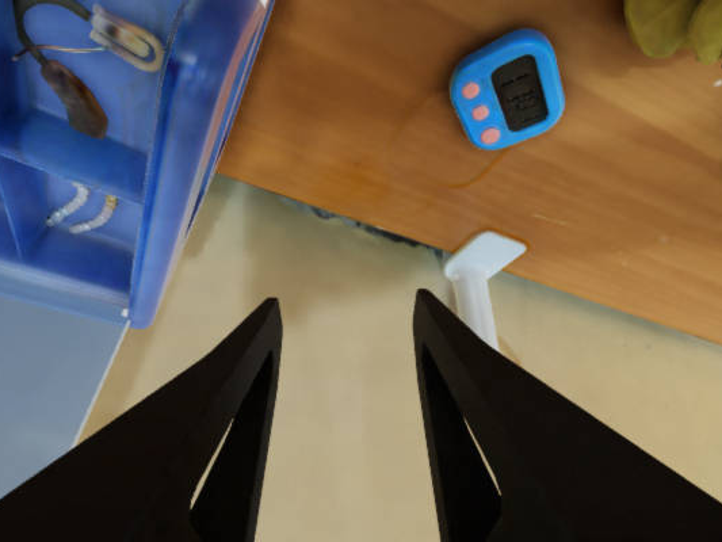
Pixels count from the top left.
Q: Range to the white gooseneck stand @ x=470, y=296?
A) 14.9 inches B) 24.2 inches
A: A
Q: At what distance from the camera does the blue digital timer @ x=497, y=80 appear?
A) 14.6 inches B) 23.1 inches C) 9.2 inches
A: C
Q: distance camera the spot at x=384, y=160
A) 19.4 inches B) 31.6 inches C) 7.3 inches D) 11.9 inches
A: D
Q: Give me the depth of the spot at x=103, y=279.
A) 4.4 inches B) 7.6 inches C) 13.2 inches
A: B
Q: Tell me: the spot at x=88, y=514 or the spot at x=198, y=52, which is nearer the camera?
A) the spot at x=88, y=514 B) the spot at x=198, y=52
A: A
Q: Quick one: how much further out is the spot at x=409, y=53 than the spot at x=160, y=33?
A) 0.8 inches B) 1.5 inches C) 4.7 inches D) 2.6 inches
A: C
